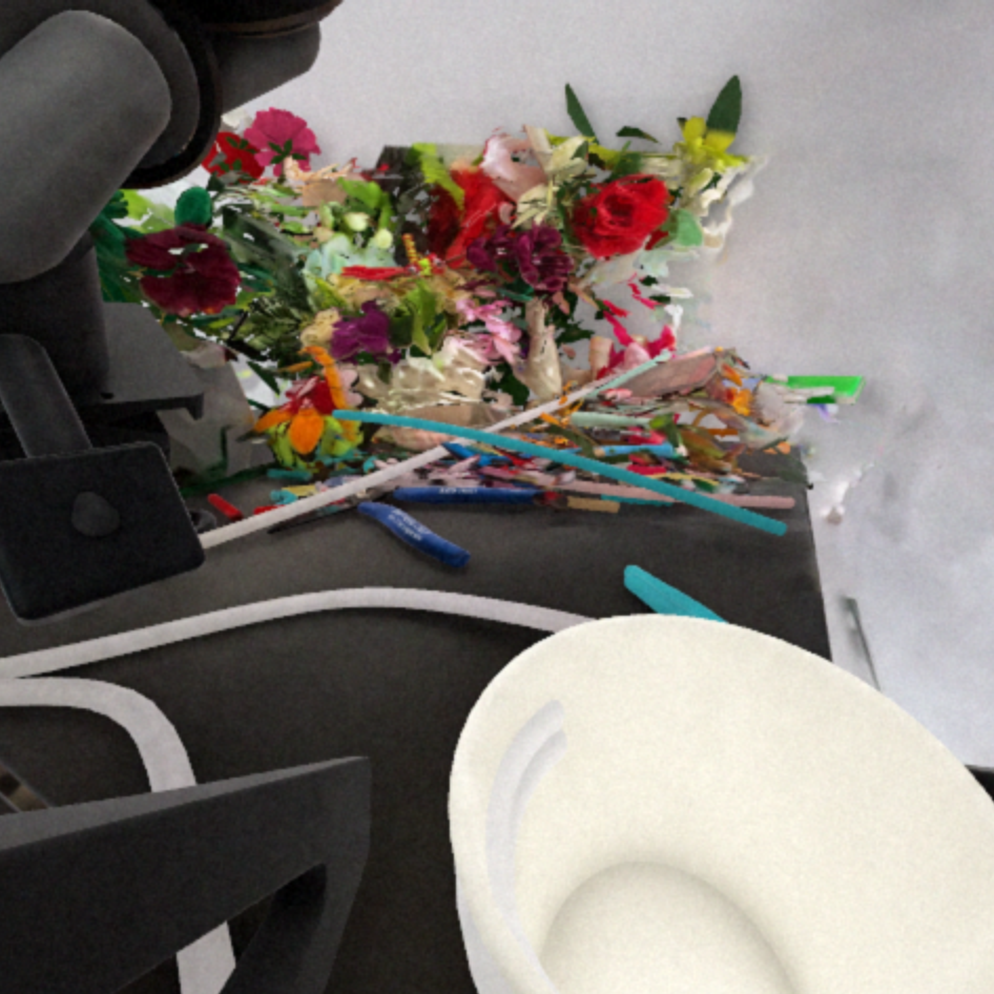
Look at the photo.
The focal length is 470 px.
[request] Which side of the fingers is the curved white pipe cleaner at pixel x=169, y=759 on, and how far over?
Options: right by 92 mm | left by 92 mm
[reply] left by 92 mm
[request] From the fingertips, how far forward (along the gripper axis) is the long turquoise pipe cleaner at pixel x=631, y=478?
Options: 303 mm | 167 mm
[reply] 167 mm
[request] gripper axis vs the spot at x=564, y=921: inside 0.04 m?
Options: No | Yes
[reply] Yes
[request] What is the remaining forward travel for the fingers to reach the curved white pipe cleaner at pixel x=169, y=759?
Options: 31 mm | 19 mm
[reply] 31 mm
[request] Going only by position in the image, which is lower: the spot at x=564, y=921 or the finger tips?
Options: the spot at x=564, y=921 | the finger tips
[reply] the spot at x=564, y=921
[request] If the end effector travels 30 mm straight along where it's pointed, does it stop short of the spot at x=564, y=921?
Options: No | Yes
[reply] No
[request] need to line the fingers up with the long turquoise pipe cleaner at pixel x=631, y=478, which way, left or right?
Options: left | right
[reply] right
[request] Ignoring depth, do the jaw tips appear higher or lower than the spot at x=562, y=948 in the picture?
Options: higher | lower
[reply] higher
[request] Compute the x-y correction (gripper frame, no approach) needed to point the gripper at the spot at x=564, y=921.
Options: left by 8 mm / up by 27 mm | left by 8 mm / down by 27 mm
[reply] left by 8 mm / down by 27 mm
